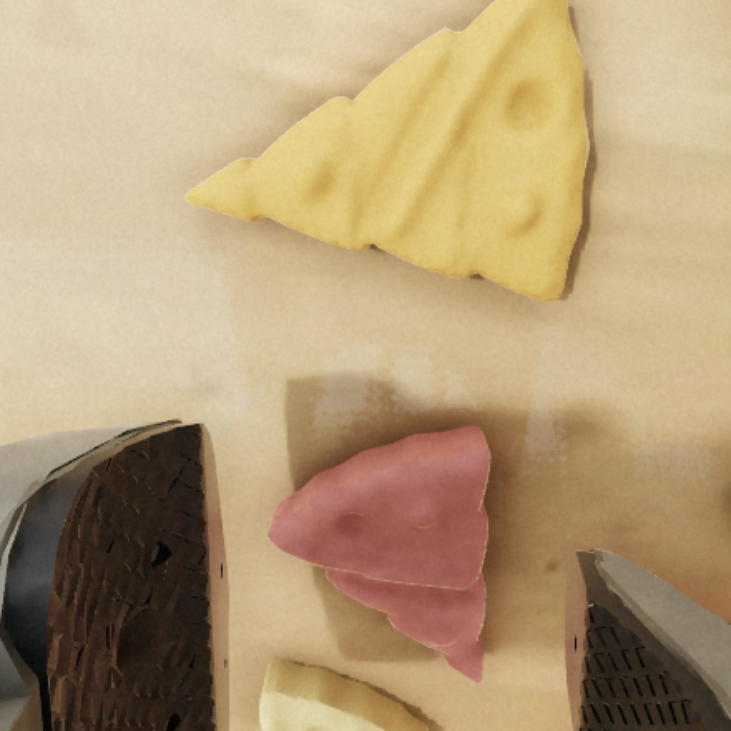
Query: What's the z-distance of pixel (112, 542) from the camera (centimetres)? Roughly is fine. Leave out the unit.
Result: 4
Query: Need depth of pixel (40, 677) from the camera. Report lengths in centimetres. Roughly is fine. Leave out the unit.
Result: 3
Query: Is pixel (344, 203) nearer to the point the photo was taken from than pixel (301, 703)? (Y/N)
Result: Y.
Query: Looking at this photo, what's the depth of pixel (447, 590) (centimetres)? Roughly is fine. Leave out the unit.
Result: 9
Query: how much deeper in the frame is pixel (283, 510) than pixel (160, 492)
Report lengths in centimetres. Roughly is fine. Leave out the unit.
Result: 4
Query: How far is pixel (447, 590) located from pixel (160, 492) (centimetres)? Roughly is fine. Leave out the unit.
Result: 6
